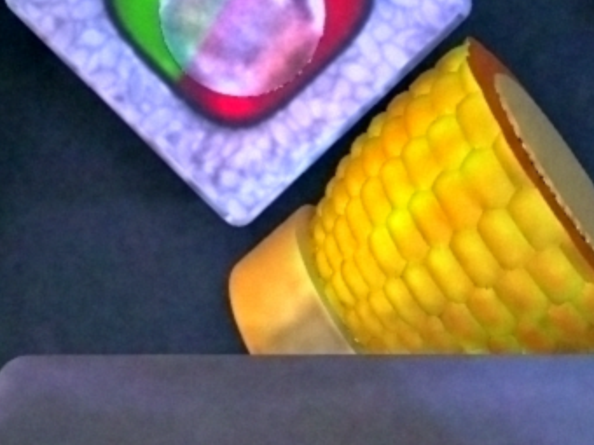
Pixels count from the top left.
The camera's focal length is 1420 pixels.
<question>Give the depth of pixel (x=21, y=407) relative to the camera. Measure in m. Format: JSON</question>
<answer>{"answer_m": 0.099}</answer>
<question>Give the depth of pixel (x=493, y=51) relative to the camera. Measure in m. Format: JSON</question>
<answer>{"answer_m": 0.177}</answer>
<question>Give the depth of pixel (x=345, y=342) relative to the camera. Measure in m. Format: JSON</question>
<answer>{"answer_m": 0.156}</answer>
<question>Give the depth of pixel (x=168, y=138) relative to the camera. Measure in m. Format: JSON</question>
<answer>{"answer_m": 0.157}</answer>
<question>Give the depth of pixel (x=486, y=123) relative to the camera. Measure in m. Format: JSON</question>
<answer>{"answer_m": 0.146}</answer>
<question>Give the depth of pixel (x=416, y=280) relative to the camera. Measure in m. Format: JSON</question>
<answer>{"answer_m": 0.149}</answer>
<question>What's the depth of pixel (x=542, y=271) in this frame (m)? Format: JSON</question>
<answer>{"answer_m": 0.145}</answer>
